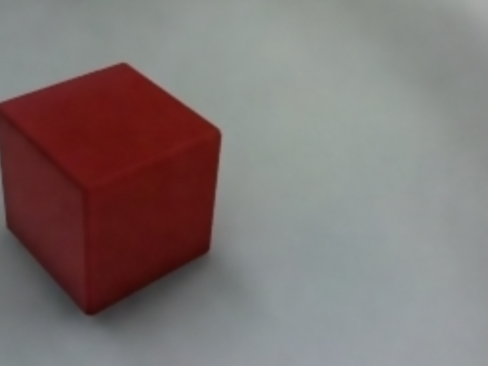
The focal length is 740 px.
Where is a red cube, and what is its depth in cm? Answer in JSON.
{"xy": [145, 197], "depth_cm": 20.6}
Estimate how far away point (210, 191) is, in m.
0.226
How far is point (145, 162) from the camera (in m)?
0.200
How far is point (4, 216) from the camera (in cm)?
25.0
